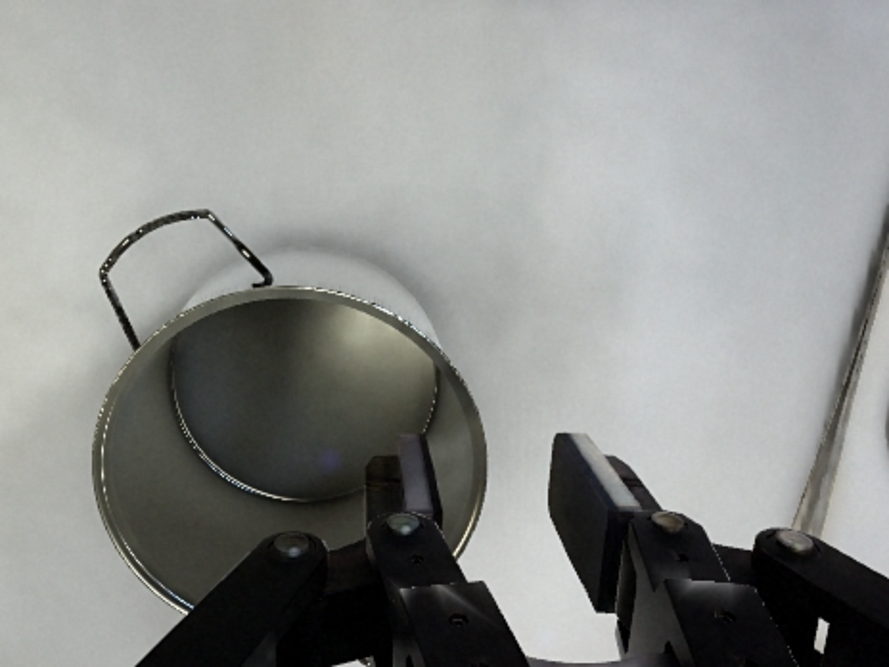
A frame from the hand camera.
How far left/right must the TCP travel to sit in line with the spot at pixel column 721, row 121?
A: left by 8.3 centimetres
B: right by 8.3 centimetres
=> B
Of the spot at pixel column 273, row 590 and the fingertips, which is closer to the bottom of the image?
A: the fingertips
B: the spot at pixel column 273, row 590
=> B
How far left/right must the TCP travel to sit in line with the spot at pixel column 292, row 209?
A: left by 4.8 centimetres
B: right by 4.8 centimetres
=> A
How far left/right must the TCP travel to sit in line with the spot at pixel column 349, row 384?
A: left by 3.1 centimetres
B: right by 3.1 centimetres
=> A
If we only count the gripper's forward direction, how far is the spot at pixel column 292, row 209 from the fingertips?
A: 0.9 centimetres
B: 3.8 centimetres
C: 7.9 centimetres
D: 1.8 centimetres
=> C
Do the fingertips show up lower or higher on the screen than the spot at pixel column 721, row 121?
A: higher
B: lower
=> B
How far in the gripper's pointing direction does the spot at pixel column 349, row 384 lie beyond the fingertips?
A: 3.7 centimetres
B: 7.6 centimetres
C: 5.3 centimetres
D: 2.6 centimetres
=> B
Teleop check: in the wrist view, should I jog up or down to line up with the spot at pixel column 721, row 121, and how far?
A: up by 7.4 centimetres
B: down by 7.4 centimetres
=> A
